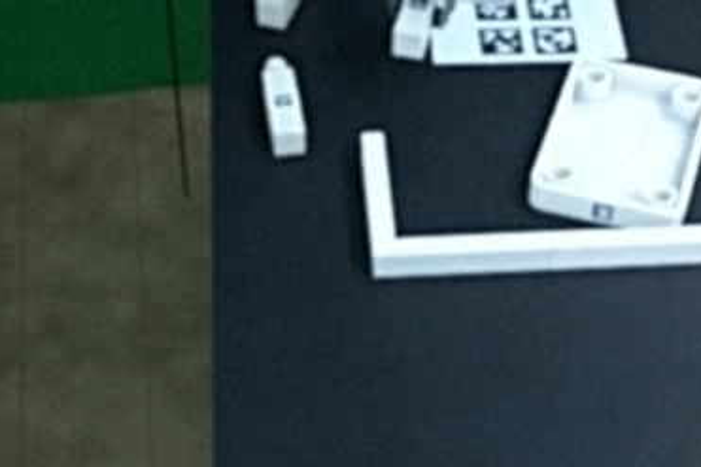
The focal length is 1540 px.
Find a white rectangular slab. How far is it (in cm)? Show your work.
Location: (620, 152)
Edge pixels: (550, 128), (697, 162)
Apparent size = √((697 - 550)² + (162 - 128)²) = 151 px
Physical size ≈ 15.2 cm
Depth = focal length × physical size / apparent size = 1540 × 15.2 / 151 = 155.0 cm
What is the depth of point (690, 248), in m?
1.481
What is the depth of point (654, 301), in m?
1.466
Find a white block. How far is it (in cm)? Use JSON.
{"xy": [418, 14], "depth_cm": 159.2}
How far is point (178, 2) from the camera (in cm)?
261.2
